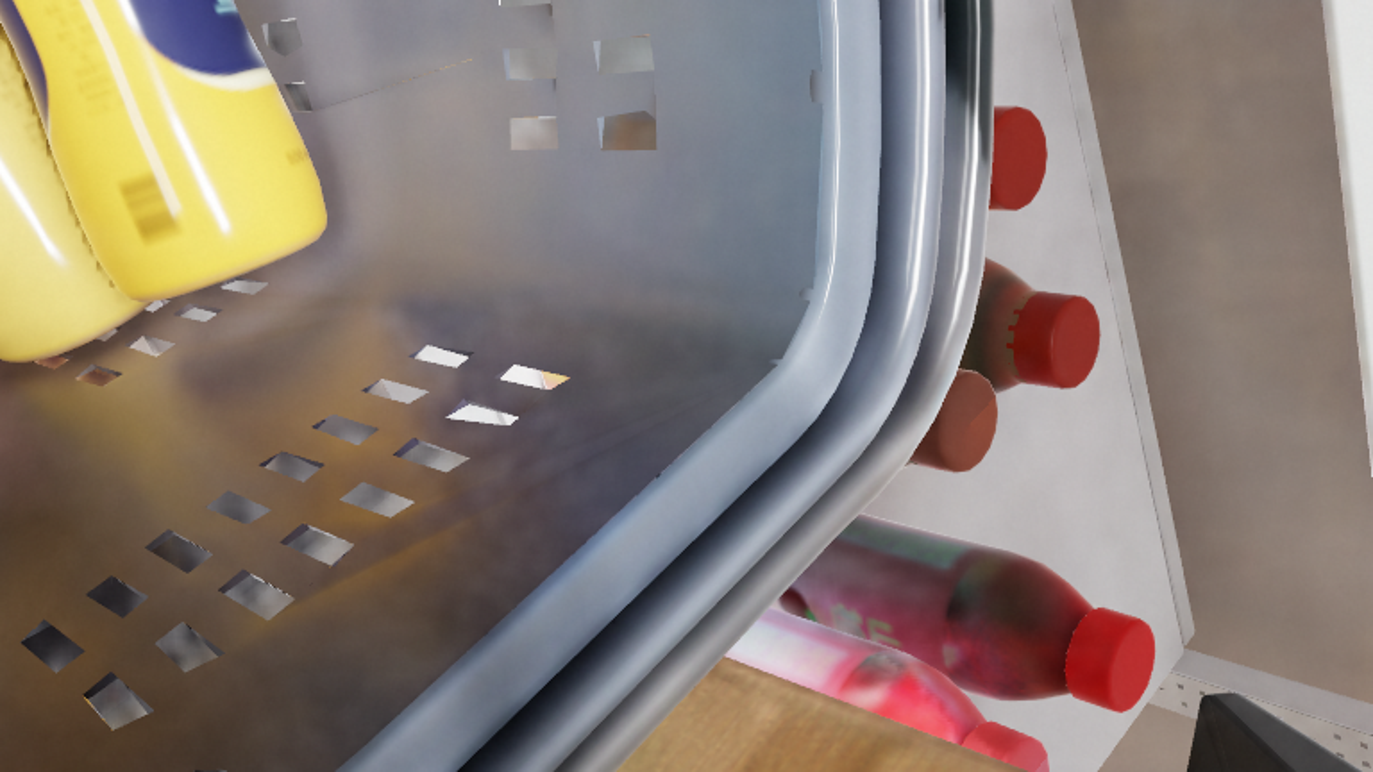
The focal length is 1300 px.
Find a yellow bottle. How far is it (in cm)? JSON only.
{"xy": [149, 195], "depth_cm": 35.7}
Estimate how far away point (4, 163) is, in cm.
37.8
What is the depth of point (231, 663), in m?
0.25
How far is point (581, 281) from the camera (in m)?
0.34
